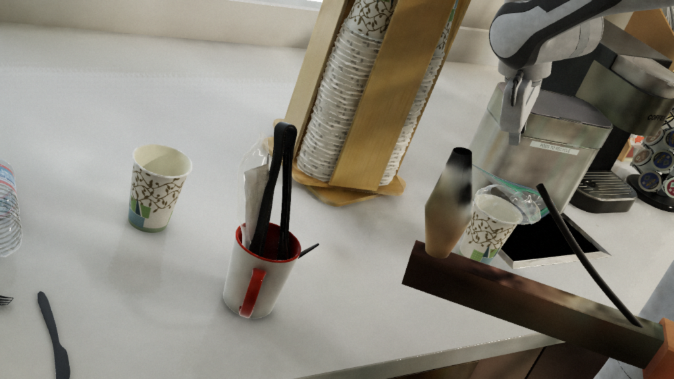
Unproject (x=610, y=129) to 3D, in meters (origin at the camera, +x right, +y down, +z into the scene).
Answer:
(0.546, -0.119, 1.579)

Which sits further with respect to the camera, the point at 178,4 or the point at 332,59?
the point at 178,4

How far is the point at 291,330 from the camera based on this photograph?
1.098 metres

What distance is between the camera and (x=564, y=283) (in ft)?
4.746

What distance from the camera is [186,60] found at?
1.732m

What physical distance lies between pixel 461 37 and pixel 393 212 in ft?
3.192

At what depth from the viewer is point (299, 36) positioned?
6.534 feet

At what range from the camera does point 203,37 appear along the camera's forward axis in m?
1.857

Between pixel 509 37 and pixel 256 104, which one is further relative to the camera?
pixel 256 104

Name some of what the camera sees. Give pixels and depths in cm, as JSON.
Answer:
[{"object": "container", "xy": [484, 197], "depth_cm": 134.2}, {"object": "plastic wrapped packet", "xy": [253, 189], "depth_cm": 105.5}, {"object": "patterned paper cup", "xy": [162, 187], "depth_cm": 112.9}]

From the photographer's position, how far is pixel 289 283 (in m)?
1.185

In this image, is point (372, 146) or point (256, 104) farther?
point (256, 104)

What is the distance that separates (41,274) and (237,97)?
2.363 ft

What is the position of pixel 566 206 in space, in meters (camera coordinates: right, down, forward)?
(0.487, 0.036, 1.679)

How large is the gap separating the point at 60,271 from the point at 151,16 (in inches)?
34.12

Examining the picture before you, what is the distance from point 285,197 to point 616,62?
0.906 m

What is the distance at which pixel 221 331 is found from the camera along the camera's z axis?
105.2cm

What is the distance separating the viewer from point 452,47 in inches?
89.75
